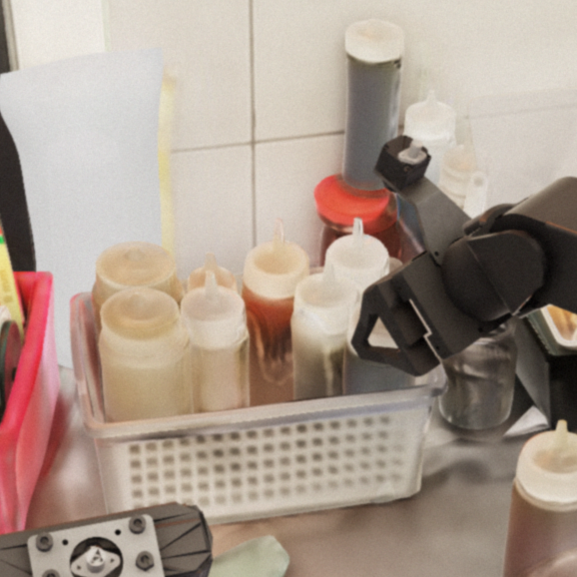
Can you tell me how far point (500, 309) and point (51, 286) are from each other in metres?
0.404

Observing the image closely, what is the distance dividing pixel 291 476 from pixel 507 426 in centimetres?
20.8

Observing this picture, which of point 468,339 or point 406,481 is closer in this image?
point 468,339

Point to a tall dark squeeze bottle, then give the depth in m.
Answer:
(376, 107), 1.352 m

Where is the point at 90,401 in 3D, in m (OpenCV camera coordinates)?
(-0.139, 0.079, 1.141)

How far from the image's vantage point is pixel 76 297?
4.091ft

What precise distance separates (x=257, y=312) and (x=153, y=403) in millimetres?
124

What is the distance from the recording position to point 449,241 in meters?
1.062

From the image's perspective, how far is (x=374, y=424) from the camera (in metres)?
1.172

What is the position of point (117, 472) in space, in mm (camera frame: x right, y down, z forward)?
(-121, 131, 1156)

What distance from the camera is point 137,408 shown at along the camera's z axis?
1.140 m

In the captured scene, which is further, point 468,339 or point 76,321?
point 76,321

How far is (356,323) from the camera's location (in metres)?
1.153

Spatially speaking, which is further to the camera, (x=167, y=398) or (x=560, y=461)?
(x=167, y=398)

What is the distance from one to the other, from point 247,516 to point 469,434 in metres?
0.202

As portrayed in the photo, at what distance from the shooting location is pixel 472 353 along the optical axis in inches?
48.75

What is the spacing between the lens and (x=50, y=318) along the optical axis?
1.285 m

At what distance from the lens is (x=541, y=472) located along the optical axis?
40.53 inches

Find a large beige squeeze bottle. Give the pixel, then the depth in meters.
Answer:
(128,339), 1.114 meters
